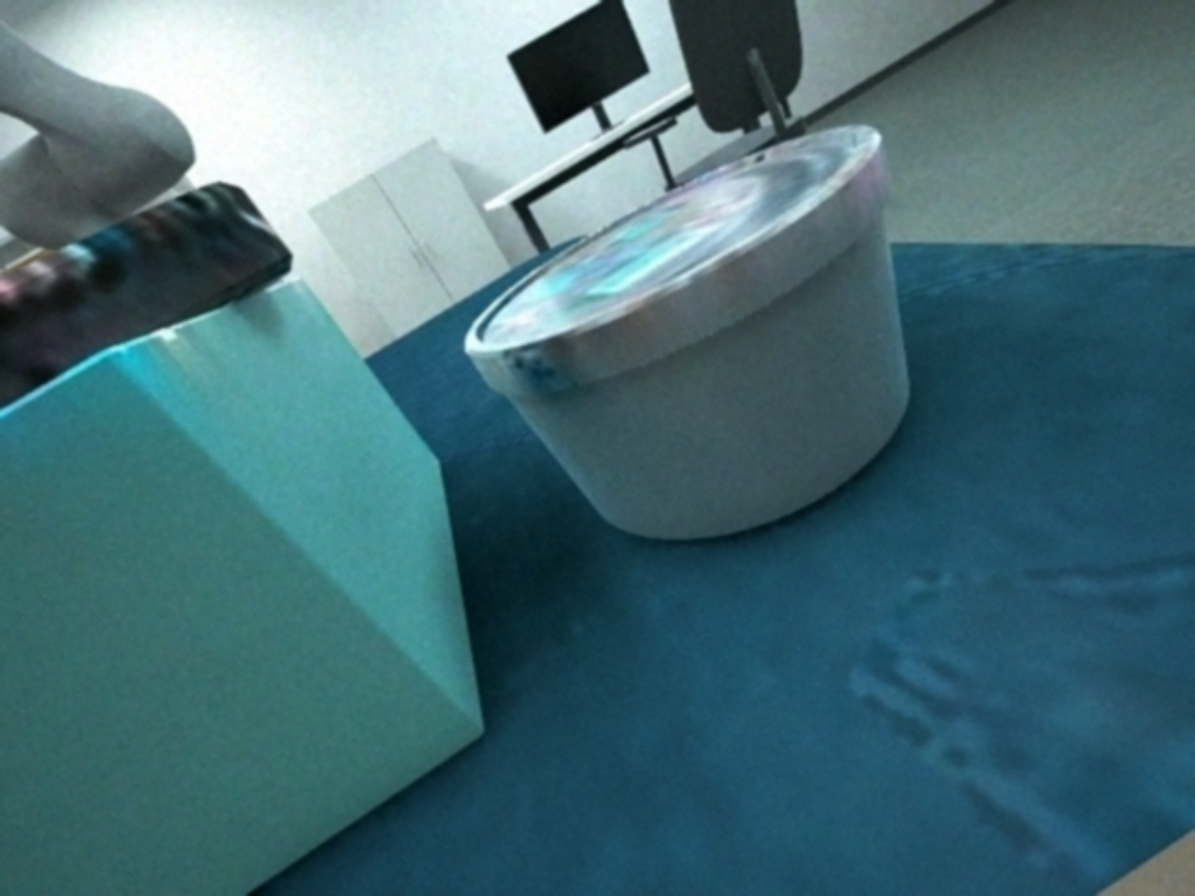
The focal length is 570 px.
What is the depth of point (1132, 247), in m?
0.153
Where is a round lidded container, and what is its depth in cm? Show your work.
Pixel: (792, 447)
Endpoints: (580, 488), (901, 334)
Apparent span = √((901 - 580)² + (488 - 334)²) = 356 px
True span ≈ 8.2 cm
Depth = focal length × true span / apparent span = 570 × 8.2 / 356 = 13.1 cm
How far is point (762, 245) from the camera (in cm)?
9.7
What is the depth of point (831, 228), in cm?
10.1
